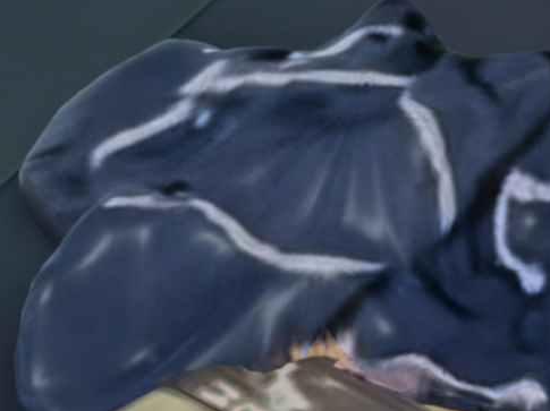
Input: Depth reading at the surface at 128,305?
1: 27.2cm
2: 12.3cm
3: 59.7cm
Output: 3: 59.7cm
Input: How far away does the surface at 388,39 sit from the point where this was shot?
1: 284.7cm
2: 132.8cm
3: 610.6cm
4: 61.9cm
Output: 4: 61.9cm
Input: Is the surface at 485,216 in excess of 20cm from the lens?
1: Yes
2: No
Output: 1: Yes
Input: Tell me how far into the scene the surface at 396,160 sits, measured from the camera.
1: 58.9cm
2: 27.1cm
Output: 1: 58.9cm
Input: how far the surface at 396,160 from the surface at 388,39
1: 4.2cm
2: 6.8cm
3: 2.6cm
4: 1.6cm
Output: 1: 4.2cm
